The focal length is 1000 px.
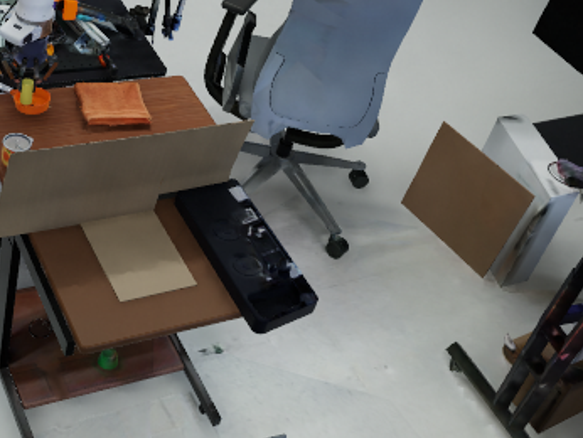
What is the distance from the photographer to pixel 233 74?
3215 millimetres

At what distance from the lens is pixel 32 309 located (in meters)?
2.887

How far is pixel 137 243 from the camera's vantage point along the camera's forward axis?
2383 mm

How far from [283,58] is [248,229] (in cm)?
76.9

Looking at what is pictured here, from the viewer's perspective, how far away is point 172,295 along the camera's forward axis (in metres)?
2.297

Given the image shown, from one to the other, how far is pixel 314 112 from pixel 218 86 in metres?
0.502

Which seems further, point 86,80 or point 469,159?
point 469,159

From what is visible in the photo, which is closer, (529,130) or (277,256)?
(277,256)

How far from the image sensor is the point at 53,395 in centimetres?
269.6

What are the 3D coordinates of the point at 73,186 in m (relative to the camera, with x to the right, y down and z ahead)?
(-0.500, -0.074, 2.271)

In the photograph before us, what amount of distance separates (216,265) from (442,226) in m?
1.487

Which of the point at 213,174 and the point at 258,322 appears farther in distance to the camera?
the point at 213,174

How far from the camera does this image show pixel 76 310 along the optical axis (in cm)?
219.0

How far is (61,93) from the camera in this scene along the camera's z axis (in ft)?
8.297

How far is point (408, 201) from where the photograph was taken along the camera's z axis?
12.322 ft

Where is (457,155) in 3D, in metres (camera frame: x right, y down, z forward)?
(0.574, -0.221, 3.517)

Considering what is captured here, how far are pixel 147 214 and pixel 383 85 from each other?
101.2 cm
